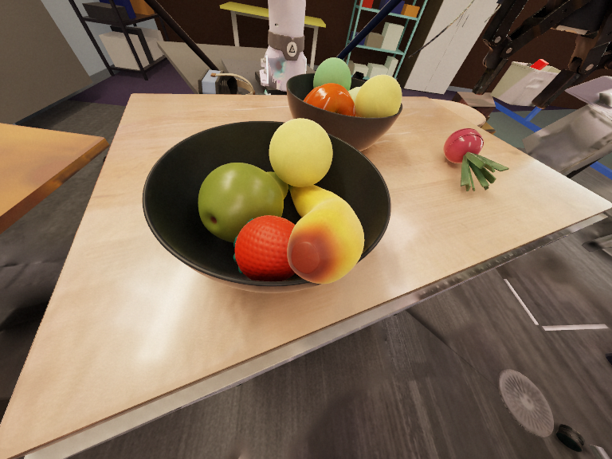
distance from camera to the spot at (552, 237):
26.2 cm
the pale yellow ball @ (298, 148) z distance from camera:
14.7 cm
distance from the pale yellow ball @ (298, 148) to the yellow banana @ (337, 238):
11.7 cm
